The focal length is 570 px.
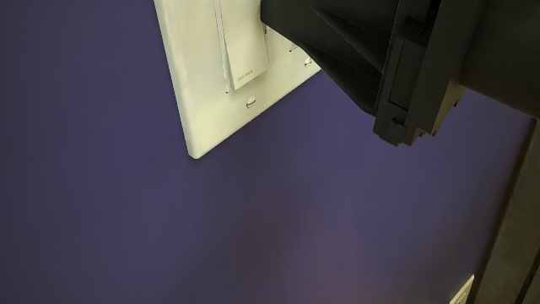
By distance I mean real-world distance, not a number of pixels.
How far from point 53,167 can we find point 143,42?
0.209 feet

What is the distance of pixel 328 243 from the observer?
488 mm

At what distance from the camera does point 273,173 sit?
36.6cm

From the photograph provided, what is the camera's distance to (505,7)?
0.172m

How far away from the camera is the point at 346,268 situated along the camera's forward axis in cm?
55.1

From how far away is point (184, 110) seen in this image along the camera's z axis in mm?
269

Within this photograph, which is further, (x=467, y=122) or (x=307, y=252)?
(x=467, y=122)

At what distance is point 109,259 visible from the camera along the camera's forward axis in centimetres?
28.9

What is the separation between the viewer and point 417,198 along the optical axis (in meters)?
0.606

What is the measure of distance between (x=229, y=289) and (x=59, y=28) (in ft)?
0.795

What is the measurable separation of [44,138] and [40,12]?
0.169 ft

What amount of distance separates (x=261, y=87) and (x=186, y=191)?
0.069 m

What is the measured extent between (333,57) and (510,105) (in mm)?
83

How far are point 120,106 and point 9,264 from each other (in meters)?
0.082

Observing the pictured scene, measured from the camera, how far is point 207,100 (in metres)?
0.275

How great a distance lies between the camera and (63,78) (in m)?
0.218

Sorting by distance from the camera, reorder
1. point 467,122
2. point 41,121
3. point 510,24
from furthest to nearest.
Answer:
point 467,122
point 41,121
point 510,24

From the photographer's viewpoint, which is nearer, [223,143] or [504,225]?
[223,143]

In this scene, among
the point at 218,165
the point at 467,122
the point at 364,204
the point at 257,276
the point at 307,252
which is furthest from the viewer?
the point at 467,122

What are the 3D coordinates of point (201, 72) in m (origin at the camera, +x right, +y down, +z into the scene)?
(-0.032, -0.037, 0.262)

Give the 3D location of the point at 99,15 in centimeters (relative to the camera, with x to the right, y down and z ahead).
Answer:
(-6.5, -5.2, 21.7)

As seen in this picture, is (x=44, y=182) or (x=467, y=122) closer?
(x=44, y=182)

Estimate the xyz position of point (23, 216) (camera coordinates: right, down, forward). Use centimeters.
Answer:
(-10.2, 2.7, 23.6)
